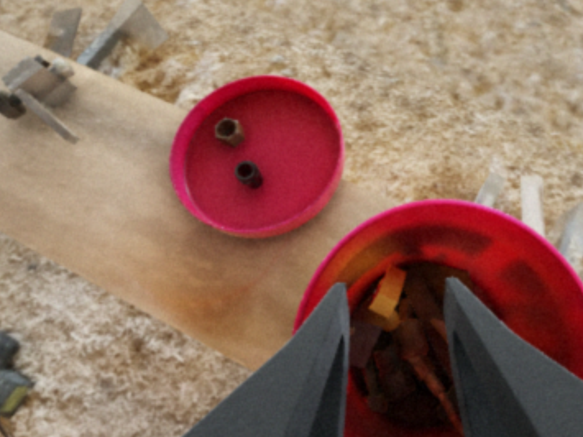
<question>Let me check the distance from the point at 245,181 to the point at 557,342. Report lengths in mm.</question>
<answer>200 mm</answer>
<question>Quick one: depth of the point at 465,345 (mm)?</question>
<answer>78 mm</answer>
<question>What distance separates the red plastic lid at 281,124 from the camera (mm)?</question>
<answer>282 mm</answer>
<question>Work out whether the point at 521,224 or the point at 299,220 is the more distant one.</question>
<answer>the point at 299,220</answer>
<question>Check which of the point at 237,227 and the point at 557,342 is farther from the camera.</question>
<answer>the point at 237,227</answer>
